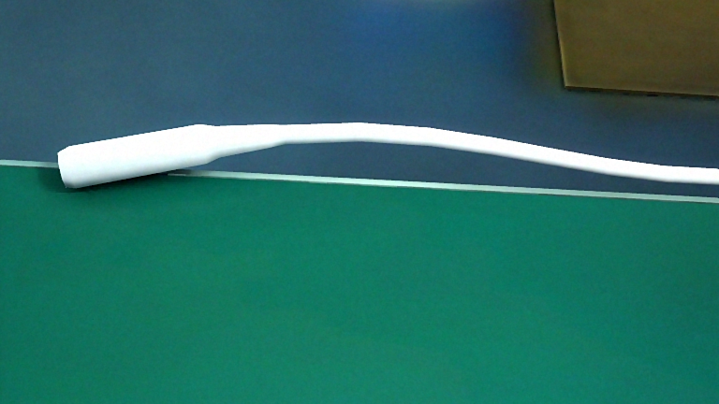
- Could you check which is nearer to the camera, pixel 159,230 or pixel 364,1?
- The nearer one is pixel 159,230.
- How far is pixel 693,56 from where the picture was taken?
- Maybe 1.51 m.
- Can you tell how much farther the camera is from pixel 677,133 than from pixel 413,192?
- Around 1.18 m deeper.
- Quick one: depth of pixel 531,93?
- It's about 1.46 m away.
- Quick one: depth of pixel 330,144?
- It's 1.38 m away.
- Say how far pixel 159,230 is from pixel 330,144.
- roughly 1.14 m
